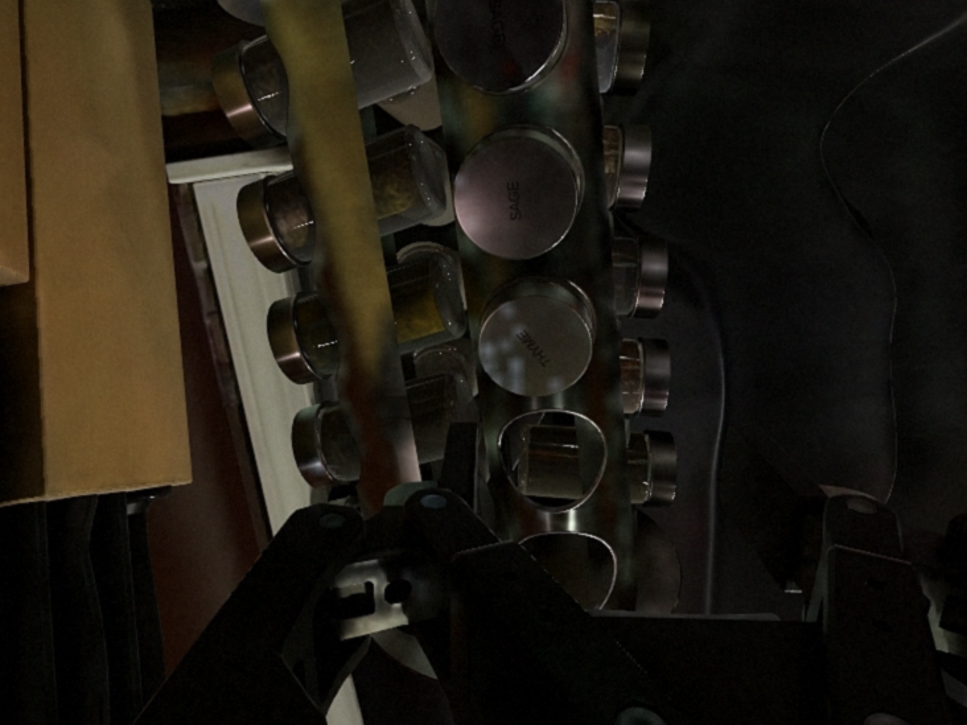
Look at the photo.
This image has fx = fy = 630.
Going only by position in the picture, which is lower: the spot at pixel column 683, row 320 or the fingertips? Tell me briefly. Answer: The fingertips are lower in the picture.
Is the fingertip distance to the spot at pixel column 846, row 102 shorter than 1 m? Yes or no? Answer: Yes.
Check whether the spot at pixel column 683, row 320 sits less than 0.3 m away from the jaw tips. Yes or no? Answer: No.
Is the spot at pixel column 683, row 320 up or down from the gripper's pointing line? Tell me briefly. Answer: Move down.
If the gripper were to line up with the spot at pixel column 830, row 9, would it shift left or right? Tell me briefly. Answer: Hmm, right.
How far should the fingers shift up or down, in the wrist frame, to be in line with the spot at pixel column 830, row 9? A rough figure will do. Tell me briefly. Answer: Jog 0.16 m up.
